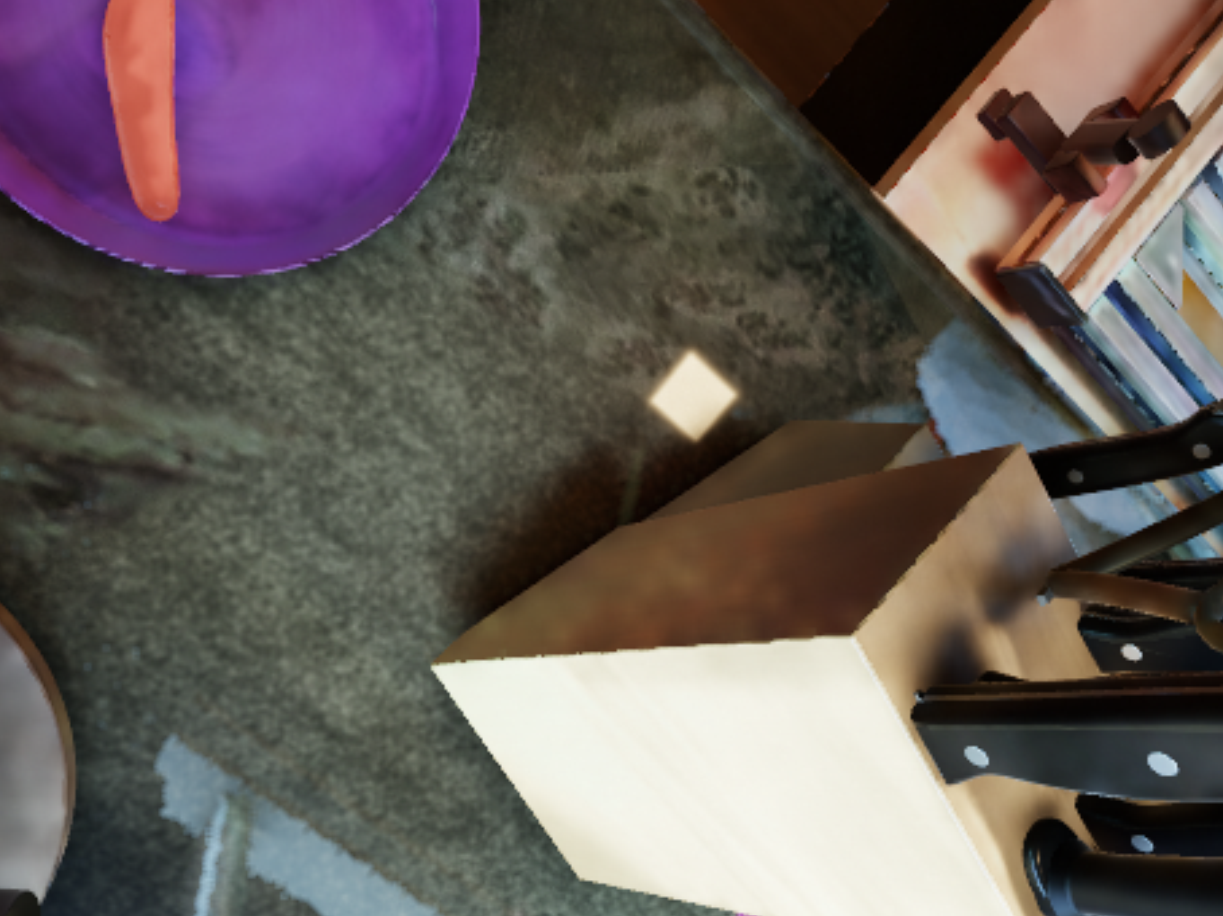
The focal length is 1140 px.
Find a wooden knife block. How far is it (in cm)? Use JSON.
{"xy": [707, 642], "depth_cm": 30.5}
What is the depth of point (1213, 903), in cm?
25.5
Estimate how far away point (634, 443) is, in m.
0.47
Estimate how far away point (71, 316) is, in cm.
40.0
